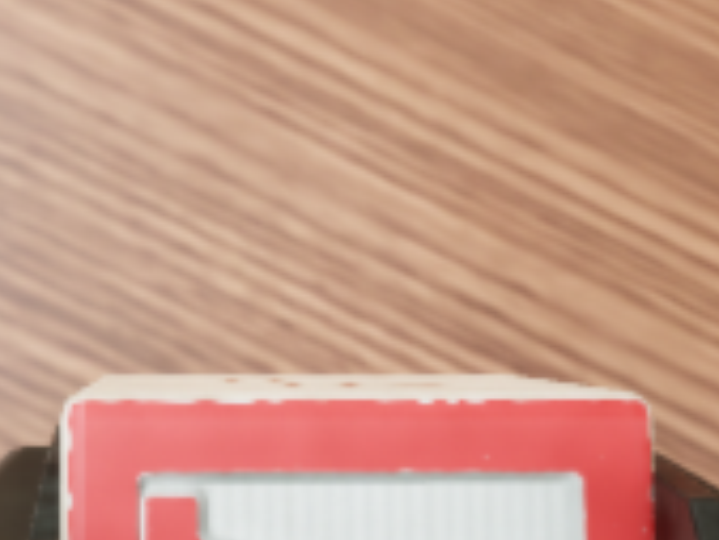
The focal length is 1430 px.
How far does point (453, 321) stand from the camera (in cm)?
14.5

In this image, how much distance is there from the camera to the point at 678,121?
149 mm

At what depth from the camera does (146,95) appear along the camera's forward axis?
143 millimetres

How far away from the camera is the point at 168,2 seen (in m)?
0.143

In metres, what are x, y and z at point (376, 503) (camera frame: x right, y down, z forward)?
(0.001, 0.012, 0.074)

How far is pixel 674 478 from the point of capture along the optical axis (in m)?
0.074

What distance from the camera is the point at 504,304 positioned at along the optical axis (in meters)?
0.146

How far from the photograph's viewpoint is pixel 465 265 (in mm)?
146

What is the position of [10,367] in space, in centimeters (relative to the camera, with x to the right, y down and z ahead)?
(-3.5, 1.0, 14.0)

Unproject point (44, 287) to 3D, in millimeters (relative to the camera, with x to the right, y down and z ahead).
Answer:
(-31, 2, 140)

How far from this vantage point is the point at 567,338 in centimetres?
14.7

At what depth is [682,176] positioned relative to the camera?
14.9cm
